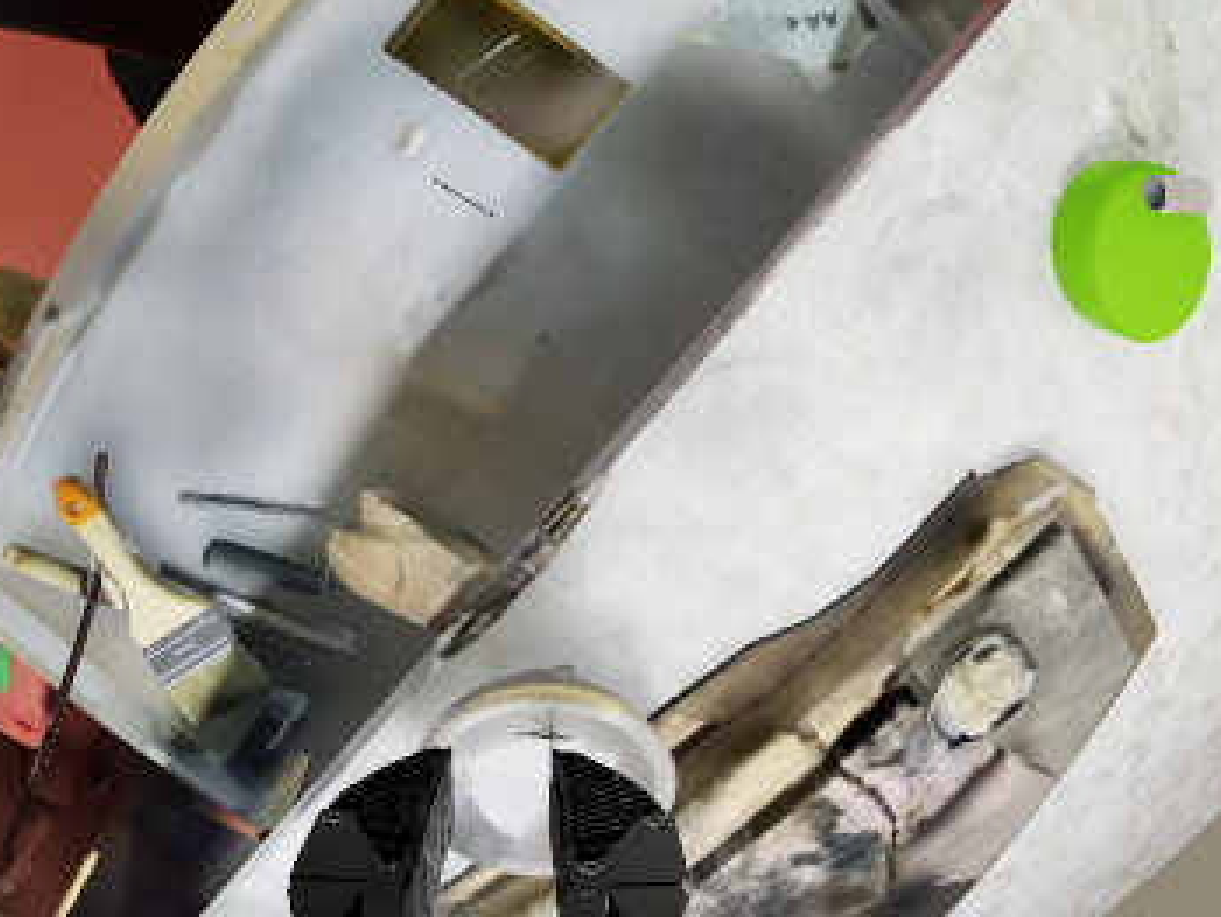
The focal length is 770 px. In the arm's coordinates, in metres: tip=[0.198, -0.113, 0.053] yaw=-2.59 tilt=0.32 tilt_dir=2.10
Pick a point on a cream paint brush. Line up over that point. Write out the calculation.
Cream paint brush: at (173, 635)
Where the gripper would land: (507, 693)
Error right in the picture ≈ -0.253 m
Error up in the picture ≈ -0.131 m (measured in the arm's xy plane; from this camera angle, the point appears above the landing spot)
Picture right, in the arm's axes = (cos(yaw), sin(yaw)) = (cos(-2.59), sin(-2.59)) = (-0.852, -0.524)
Picture up, in the arm's axes = (-sin(yaw), cos(yaw)) = (0.524, -0.852)
Move = error right * picture right + error up * picture up = -0.253 * (-0.852, -0.524) + (-0.131) * (0.524, -0.852) = (0.147, 0.244) m
Target = tip + move = (0.198, -0.113) + (0.147, 0.244) = (0.345, 0.131) m
Length of the move = sqrt(0.147^2 + 0.244^2) = 0.285 m
Lined up before moving (within 0.02 m)? 0.285 >= 0.02, so no
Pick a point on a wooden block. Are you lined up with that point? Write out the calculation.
Wooden block: at (393, 554)
Where the gripper would land: (507, 693)
Error right in the picture ≈ -0.047 m
Error up in the picture ≈ 0.019 m
Picture right, in the arm's axes = (cos(yaw), sin(yaw)) = (cos(-2.59), sin(-2.59)) = (-0.852, -0.524)
Picture up, in the arm's axes = (-sin(yaw), cos(yaw)) = (0.524, -0.852)
Move = error right * picture right + error up * picture up = -0.047 * (-0.852, -0.524) + 0.019 * (0.524, -0.852) = (0.050, 0.008) m
Target = tip + move = (0.198, -0.113) + (0.050, 0.008) = (0.248, -0.105) m
Length of the move = sqrt(0.050^2 + 0.008^2) = 0.051 m
Lined up (within 0.02 m)? 0.051 >= 0.02, so no
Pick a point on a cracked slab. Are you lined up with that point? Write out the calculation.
Cracked slab: at (806, 845)
Where the gripper would land: (507, 693)
Error right in the picture ≈ 0.112 m
Error up in the picture ≈ -0.066 m
Picture right, in the arm's axes = (cos(yaw), sin(yaw)) = (cos(-2.59), sin(-2.59)) = (-0.852, -0.524)
Picture up, in the arm's axes = (-sin(yaw), cos(yaw)) = (0.524, -0.852)
Move = error right * picture right + error up * picture up = 0.112 * (-0.852, -0.524) + (-0.066) * (0.524, -0.852) = (-0.130, -0.002) m
Target = tip + move = (0.198, -0.113) + (-0.130, -0.002) = (0.068, -0.115) m
Length of the move = sqrt((-0.130)^2 + (-0.002)^2) = 0.130 m
Lined up (within 0.02 m)? 0.130 >= 0.02, so no
